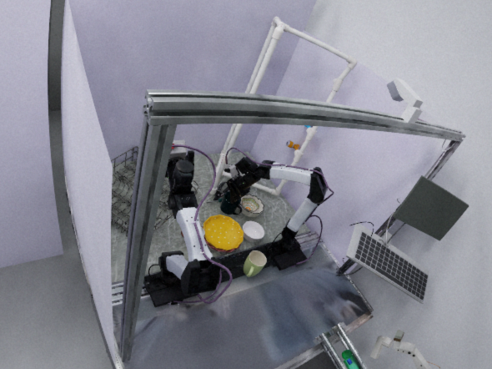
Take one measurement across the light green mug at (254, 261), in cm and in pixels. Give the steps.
Actual span ≈ 11.4 cm
Edge pixels: (244, 272), (262, 253)
Span in the image = √((262 − 244)² + (272 − 253)²) = 26 px
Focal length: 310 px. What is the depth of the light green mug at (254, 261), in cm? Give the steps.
Distance = focal length × actual span ÷ span in the image = 310 × 11.4 ÷ 26 = 135.9 cm
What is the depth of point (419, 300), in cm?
110.5
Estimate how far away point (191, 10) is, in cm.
113.5
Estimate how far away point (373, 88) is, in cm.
120.6
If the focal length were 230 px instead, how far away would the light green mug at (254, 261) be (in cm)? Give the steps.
Distance = focal length × actual span ÷ span in the image = 230 × 11.4 ÷ 26 = 100.8 cm
